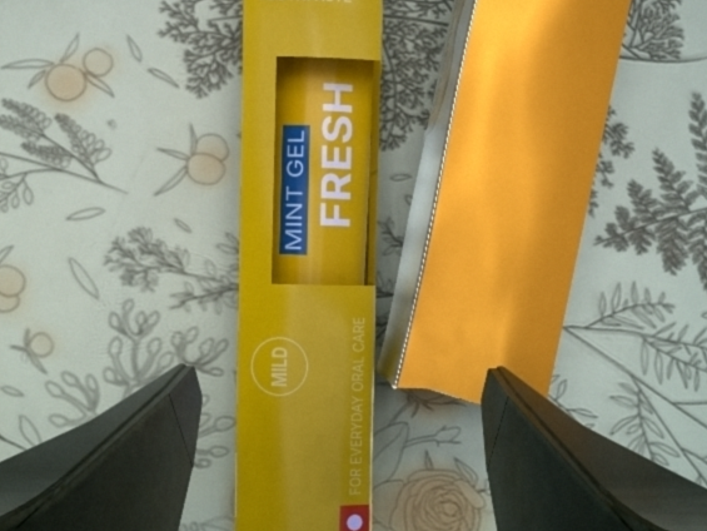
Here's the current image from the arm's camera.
**Question:** Measure how far the orange toothpaste box at (508, 286) and the yellow toothpaste box at (299, 494) are from each other. No need to be exact.
**Answer:** 7 cm

**Question:** Which is nearer to the camera, would you say: the yellow toothpaste box at (299, 494) or the point at (194, 41)?
**Answer:** the yellow toothpaste box at (299, 494)

**Question:** the camera and the point at (209, 356) less than 10 cm apart? Answer yes or no.
**Answer:** no

**Question:** Looking at this photo, what's the depth of the orange toothpaste box at (508, 286)? No need to be exact.
**Answer:** 19 cm

